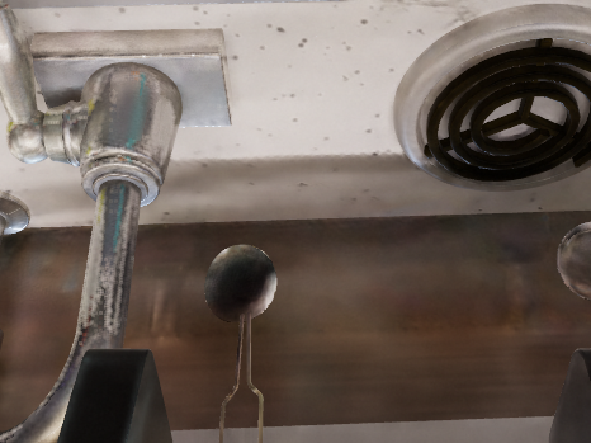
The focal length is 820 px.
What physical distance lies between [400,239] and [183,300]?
5.45 inches

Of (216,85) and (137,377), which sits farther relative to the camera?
(216,85)

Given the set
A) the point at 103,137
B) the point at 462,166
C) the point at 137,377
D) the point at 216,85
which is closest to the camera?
the point at 137,377

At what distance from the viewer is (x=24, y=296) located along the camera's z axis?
498 mm

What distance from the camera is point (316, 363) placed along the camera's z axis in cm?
46.5

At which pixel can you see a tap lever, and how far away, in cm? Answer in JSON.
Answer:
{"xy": [25, 144], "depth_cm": 37.9}

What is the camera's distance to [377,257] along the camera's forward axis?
504mm

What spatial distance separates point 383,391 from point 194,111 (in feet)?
0.60

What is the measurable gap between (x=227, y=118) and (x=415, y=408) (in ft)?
0.61

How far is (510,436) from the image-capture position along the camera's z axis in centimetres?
41.0

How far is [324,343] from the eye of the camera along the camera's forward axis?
47.2cm

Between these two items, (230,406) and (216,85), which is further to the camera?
(230,406)

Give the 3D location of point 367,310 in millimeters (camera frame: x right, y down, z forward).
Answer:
(42, 52, 483)

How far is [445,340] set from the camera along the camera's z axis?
470 millimetres

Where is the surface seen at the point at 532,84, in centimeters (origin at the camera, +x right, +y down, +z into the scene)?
(11.8, -6.9, 40.3)

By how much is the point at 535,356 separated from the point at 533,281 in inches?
1.96

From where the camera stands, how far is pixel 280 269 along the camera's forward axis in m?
0.50

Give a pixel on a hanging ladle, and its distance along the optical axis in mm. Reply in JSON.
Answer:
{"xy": [246, 295], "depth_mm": 427}

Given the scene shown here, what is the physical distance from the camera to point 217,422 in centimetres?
44.8
